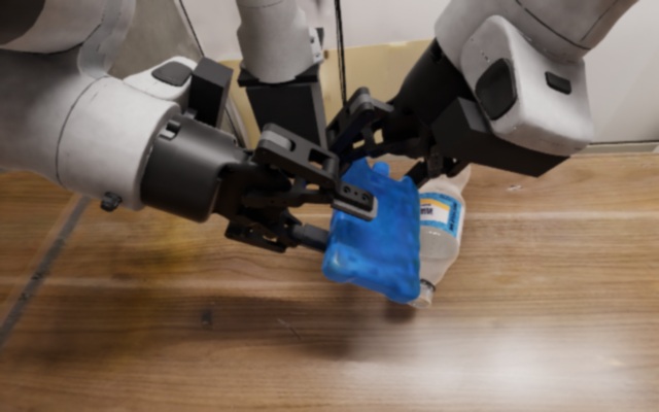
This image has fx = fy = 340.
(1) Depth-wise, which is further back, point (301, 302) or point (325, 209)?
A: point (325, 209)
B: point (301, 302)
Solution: A
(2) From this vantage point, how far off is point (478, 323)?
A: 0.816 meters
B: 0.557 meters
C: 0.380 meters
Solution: C
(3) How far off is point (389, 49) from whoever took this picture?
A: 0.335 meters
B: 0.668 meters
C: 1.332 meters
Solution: C
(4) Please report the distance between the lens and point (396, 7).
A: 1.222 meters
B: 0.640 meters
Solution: A
